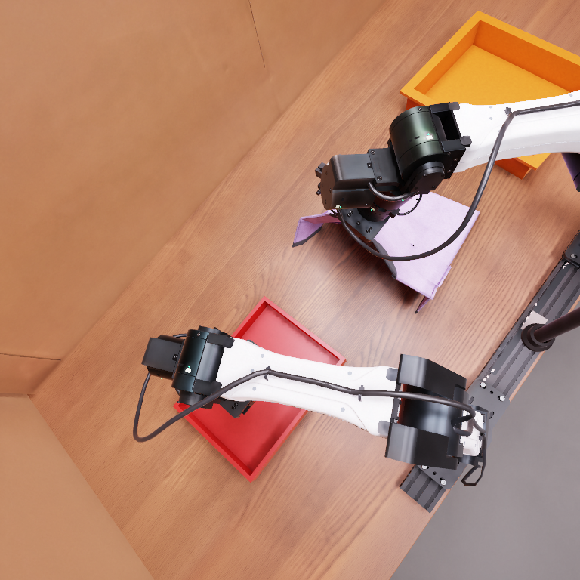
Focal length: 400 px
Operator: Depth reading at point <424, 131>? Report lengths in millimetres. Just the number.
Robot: 443
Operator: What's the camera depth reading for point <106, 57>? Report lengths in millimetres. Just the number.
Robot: 636
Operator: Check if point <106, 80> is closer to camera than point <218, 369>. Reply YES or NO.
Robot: NO
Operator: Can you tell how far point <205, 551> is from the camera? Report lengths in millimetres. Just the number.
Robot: 768
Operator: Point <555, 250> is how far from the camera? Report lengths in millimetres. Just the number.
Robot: 832
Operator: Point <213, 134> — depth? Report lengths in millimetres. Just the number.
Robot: 903
